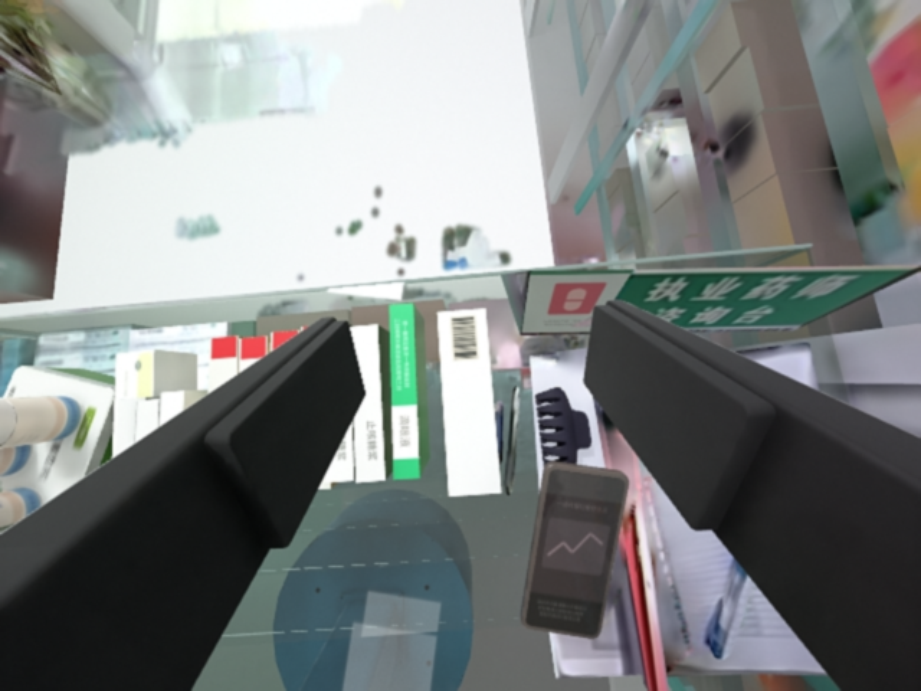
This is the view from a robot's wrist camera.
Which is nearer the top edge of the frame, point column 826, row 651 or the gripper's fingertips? the gripper's fingertips
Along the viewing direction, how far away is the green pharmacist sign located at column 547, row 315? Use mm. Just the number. 273
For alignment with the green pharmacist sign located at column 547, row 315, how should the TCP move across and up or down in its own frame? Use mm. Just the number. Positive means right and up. (83, -57)
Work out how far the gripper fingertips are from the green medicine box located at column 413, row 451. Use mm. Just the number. 187
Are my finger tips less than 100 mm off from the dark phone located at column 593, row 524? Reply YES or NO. NO
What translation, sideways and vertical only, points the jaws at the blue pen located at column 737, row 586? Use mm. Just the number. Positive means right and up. (249, -273)
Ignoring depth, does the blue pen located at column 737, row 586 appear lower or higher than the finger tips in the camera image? lower
